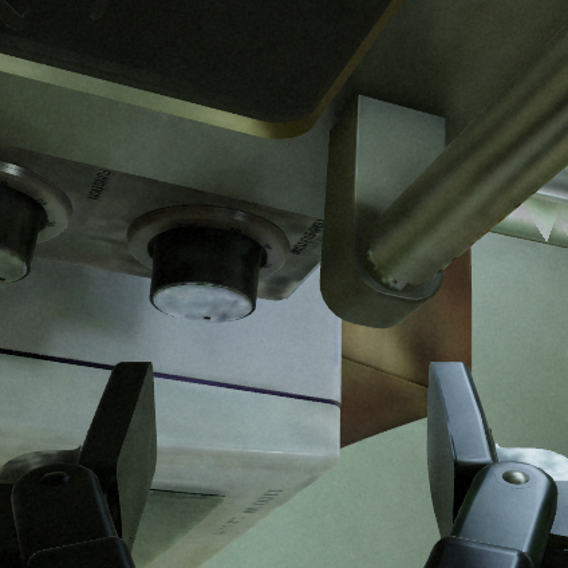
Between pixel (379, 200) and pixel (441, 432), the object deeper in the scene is pixel (379, 200).
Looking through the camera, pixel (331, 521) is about 42.7 inches away.
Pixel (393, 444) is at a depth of 44.8 inches.
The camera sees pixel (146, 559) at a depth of 21.7 inches.
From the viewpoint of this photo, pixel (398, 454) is 44.7 inches away.
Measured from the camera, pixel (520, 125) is 6.3 inches away.
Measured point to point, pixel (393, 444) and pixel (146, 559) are 24.2 inches apart.
